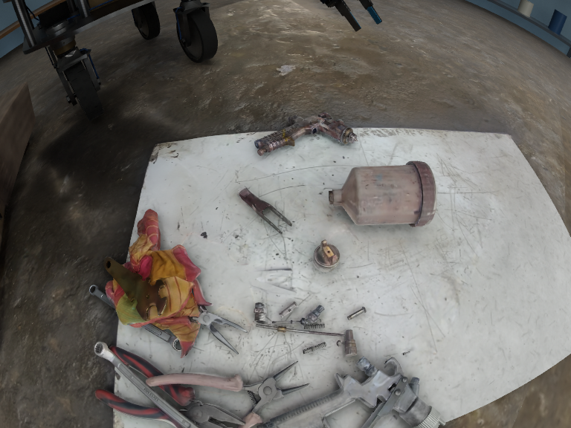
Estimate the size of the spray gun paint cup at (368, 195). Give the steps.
Physical size: about 12.7 cm
Opposite edges: (328, 197), (421, 193)
Size in pixels = sqrt((421 - 328)^2 + (197 - 193)^2) = 93 px
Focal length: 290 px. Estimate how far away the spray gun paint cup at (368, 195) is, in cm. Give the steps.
Depth = focal length * physical size / size in pixels = 290 * 12.7 / 93 = 39.6 cm
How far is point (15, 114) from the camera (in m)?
0.453
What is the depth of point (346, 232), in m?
0.418
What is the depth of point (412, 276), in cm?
37.6
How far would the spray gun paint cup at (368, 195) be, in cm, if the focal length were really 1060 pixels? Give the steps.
Depth = focal length * physical size / size in pixels = 1060 * 12.7 / 93 = 144.8 cm
